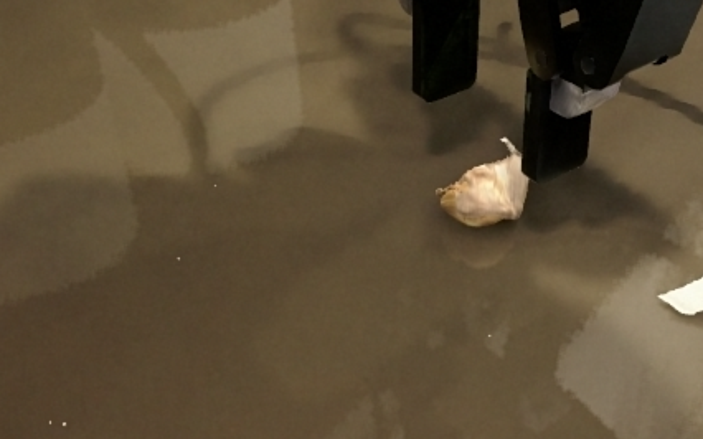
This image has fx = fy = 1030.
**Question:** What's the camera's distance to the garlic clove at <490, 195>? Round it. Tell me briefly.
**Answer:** Depth: 13in.

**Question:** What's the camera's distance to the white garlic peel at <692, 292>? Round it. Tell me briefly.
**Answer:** Depth: 12in.

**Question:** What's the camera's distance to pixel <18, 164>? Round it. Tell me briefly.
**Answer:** Depth: 15in.

